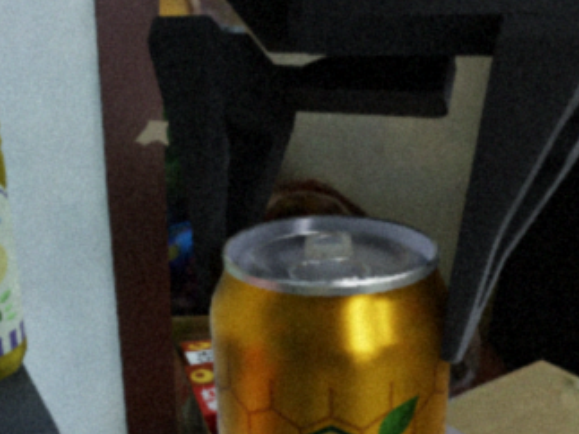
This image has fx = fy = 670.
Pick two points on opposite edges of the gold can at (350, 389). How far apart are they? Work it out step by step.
Physical span ~ 6.0 cm
Edge pixels: (215, 389), (447, 389)
Span in pixels = 447 - 215 = 232 px
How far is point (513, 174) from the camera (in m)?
0.146
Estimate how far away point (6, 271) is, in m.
0.307
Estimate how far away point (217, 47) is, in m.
0.176
